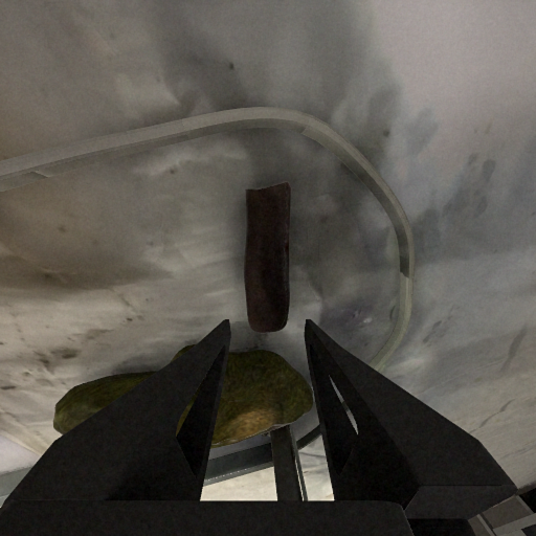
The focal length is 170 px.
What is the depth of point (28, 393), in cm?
15.0
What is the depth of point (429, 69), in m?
0.092
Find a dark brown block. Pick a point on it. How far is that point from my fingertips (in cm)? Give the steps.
Where the fingertips would meet: pixel (267, 328), depth ≈ 11.1 cm
Dark brown block: pixel (271, 272), depth ≈ 10.5 cm
Ahead = object depth - fingertip depth = 10.5 - 11.1 = -0.6 cm
Right of the fingertips ≈ 0.2 cm
Down from the fingertips ≈ -3.5 cm
Straight-line distance = √(ahead² + right² + down²) = √((-0.6)² + 0.2² + (-3.5)²) = 3.6 cm
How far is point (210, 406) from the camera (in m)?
0.081
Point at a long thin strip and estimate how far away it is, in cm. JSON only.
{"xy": [248, 118], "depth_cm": 8.1}
